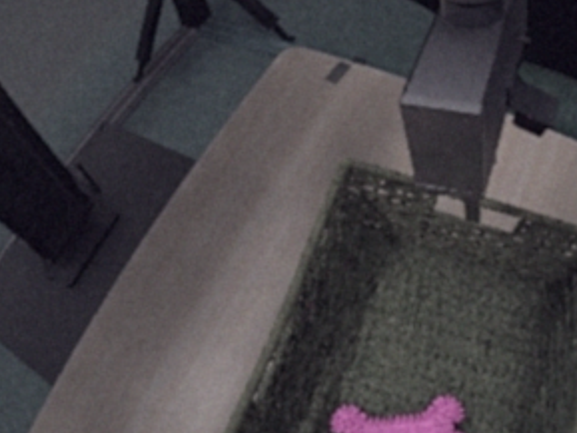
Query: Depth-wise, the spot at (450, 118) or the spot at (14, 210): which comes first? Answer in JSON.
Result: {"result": "spot at (450, 118)"}
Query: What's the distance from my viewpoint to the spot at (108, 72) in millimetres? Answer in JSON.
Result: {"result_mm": 1689}
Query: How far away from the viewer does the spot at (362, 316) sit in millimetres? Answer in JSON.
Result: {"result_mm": 517}
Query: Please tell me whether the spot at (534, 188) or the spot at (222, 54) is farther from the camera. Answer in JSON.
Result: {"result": "spot at (222, 54)"}
